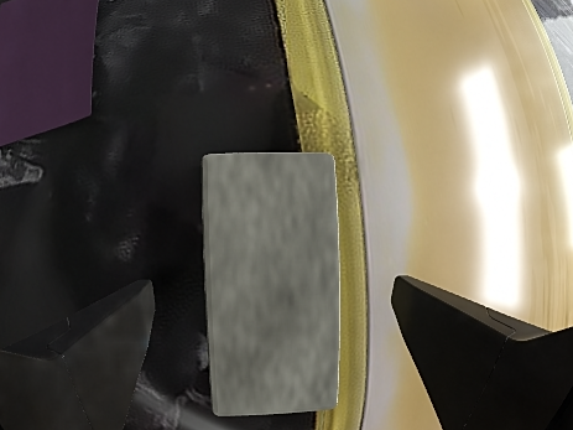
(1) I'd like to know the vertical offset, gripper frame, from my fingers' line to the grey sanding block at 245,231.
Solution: 1.2 cm up
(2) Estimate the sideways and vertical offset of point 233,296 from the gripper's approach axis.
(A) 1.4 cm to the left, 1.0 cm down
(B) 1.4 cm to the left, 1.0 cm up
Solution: (A) 1.4 cm to the left, 1.0 cm down
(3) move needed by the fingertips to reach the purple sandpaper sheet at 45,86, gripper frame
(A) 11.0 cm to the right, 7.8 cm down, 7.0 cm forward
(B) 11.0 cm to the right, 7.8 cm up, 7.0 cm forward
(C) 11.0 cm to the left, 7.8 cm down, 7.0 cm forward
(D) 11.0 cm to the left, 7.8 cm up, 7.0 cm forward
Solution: (D) 11.0 cm to the left, 7.8 cm up, 7.0 cm forward
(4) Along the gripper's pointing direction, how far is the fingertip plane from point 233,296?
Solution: 1.7 cm
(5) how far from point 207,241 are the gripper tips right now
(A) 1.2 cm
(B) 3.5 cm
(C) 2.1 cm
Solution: (B) 3.5 cm
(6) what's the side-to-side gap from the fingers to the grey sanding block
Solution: 0.9 cm to the left
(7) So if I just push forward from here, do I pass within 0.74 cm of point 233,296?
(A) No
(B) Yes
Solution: (A) No
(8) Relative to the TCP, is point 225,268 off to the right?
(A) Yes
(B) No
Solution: (B) No
